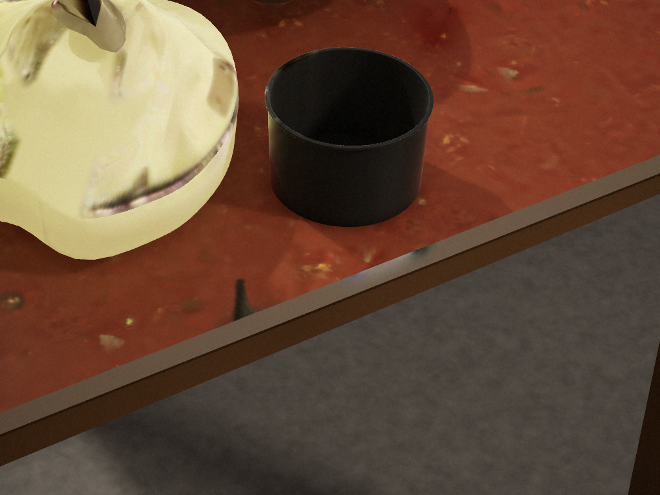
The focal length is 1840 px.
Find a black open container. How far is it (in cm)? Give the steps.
Location: (360, 131)
Endpoints: (268, 136), (426, 136)
Size in the image = 426 - 268 = 158 px
True size ~ 10.4 cm
Depth = focal length * true size / size in the image = 1840 * 10.4 / 158 = 121.1 cm
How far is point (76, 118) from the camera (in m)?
1.184
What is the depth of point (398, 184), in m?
1.217
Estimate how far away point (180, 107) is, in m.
1.210
